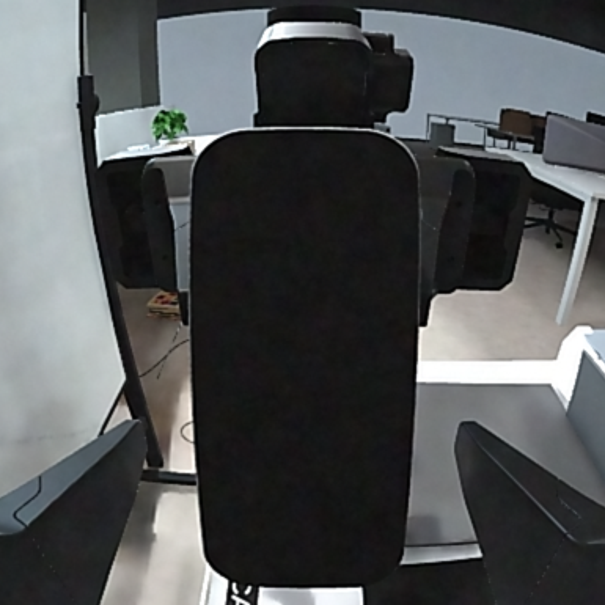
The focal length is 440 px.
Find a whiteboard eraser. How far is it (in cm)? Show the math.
Location: (305, 470)
Edge pixels: (190, 358), (418, 358)
Apparent size = 418 − 190 = 228 px
True size ≈ 5.5 cm
Depth = focal length × true size ÷ apparent size = 440 × 5.5 ÷ 228 = 10.6 cm
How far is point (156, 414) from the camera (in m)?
1.54
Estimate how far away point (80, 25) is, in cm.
55.3
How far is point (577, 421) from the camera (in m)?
0.43
